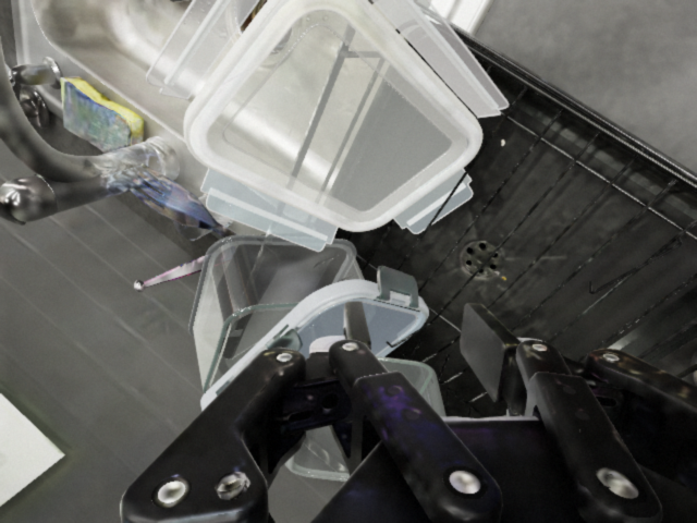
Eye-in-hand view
How far from the camera would you say the food container lid @ 333,146 is? I need it in meters.
Answer: 0.271 m
Camera-to-spot at 564,75 range? I need it in meters.
Answer: 0.302 m
camera to the spot at 550,194 distance pls
I need it in meters.
Answer: 0.312 m
Which is at a greater distance from the camera, the tap spout @ 15,138 or the spot at 594,520?
Answer: the tap spout @ 15,138
Quick one: depth of the spot at 158,238? I need it in meters.
Answer: 0.598 m
For this image, determine the depth of the spot at 471,437. I need it in meters.
Answer: 0.087 m
Compute the norm of the vector from the food container lid @ 333,146 to the spot at 550,194. I need it in meters.
Answer: 0.168 m
